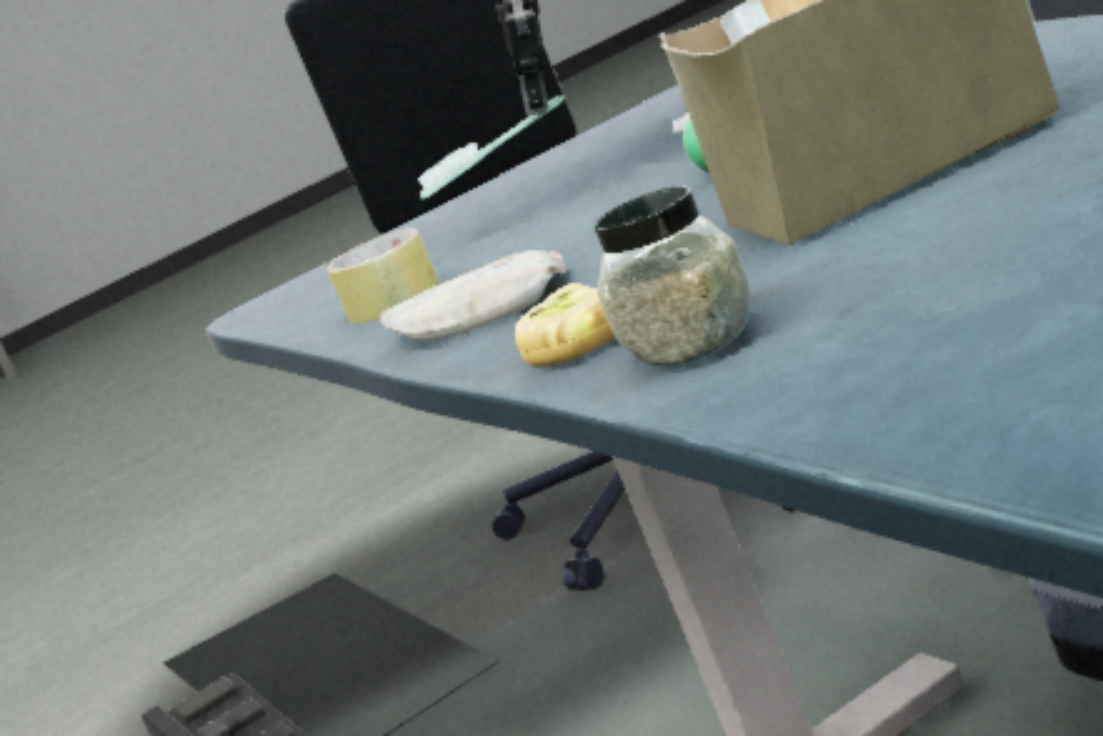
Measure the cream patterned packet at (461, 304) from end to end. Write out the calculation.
Actual span ~ 14.5 cm
Edges: (396, 332), (562, 263)
Span in the image = sqrt((562 - 396)**2 + (332 - 263)**2) = 180 px
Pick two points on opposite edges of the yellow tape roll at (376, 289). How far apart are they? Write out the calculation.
Actual span ~ 8.8 cm
Edges: (338, 295), (428, 255)
Span in the image = sqrt((428 - 338)**2 + (295 - 255)**2) = 98 px
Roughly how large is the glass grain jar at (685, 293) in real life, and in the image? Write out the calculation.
Actual span ~ 9.2 cm
Edges: (608, 324), (744, 270)
Span in the image = sqrt((744 - 608)**2 + (324 - 270)**2) = 146 px
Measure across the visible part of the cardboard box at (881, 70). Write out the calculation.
Actual span ~ 25.4 cm
Edges: (701, 149), (1027, 7)
Span in the image = sqrt((1027 - 701)**2 + (149 - 7)**2) = 356 px
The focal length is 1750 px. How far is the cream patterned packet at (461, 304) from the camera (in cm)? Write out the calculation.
Distance from the camera = focal length * actual span / span in the image = 1750 * 14.5 / 180 = 141.0 cm
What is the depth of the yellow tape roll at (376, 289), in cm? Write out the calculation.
Distance from the camera = focal length * actual span / span in the image = 1750 * 8.8 / 98 = 157.1 cm
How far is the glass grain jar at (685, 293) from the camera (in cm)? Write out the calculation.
Distance from the camera = focal length * actual span / span in the image = 1750 * 9.2 / 146 = 110.3 cm
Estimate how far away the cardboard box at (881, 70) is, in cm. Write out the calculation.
Distance from the camera = focal length * actual span / span in the image = 1750 * 25.4 / 356 = 124.9 cm
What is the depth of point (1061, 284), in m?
0.983
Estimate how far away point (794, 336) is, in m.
1.079
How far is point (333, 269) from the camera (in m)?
1.571
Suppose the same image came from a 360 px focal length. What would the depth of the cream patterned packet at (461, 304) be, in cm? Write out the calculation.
Distance from the camera = focal length * actual span / span in the image = 360 * 14.5 / 180 = 29.0 cm
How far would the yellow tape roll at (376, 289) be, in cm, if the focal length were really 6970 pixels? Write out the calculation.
Distance from the camera = focal length * actual span / span in the image = 6970 * 8.8 / 98 = 625.9 cm
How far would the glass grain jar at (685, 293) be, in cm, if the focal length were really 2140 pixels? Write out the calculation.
Distance from the camera = focal length * actual span / span in the image = 2140 * 9.2 / 146 = 134.8 cm
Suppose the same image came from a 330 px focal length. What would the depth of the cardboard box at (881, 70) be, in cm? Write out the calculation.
Distance from the camera = focal length * actual span / span in the image = 330 * 25.4 / 356 = 23.5 cm
